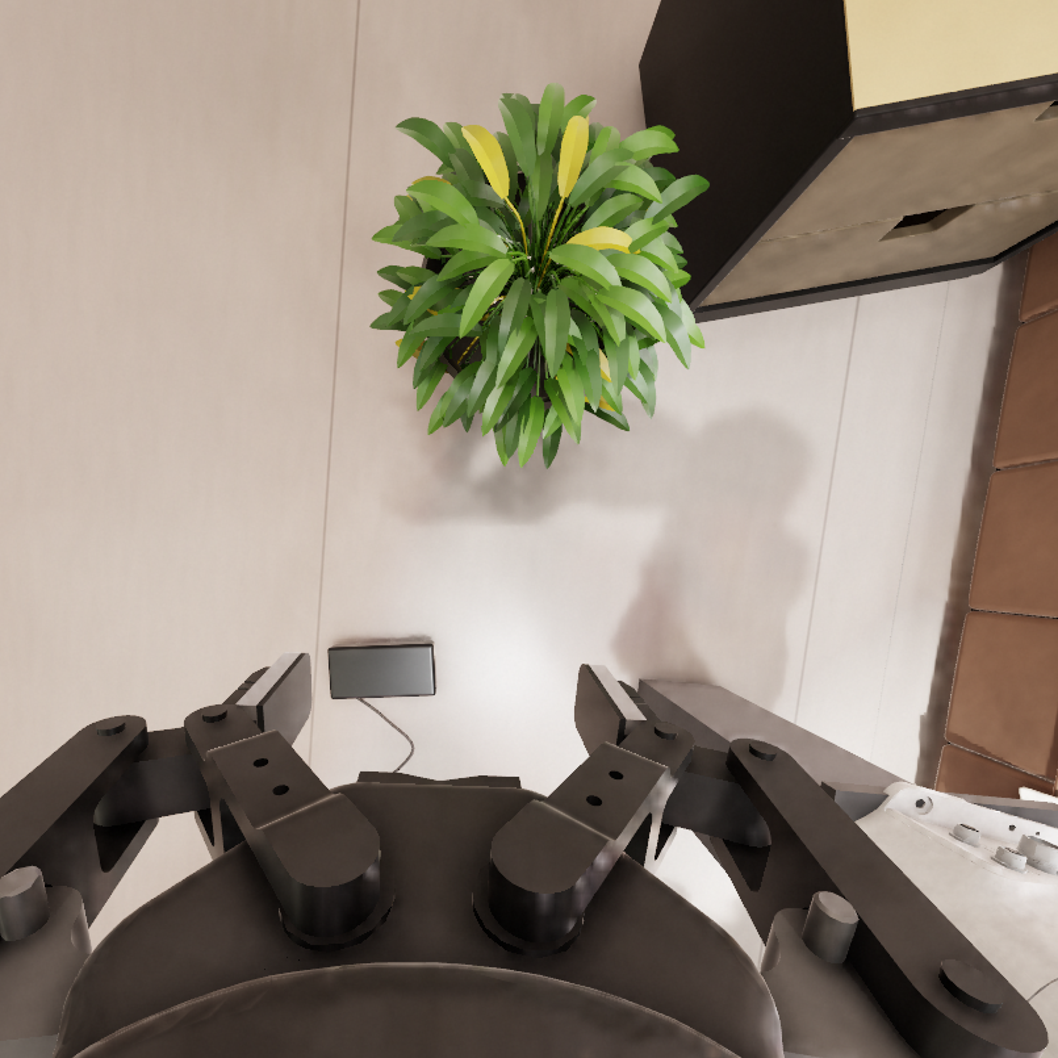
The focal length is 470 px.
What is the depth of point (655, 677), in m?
0.823
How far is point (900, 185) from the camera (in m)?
0.510
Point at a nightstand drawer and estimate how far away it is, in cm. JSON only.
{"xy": [937, 234], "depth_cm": 62.1}
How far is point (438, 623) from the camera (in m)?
0.821
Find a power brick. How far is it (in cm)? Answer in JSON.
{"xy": [347, 664], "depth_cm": 78.8}
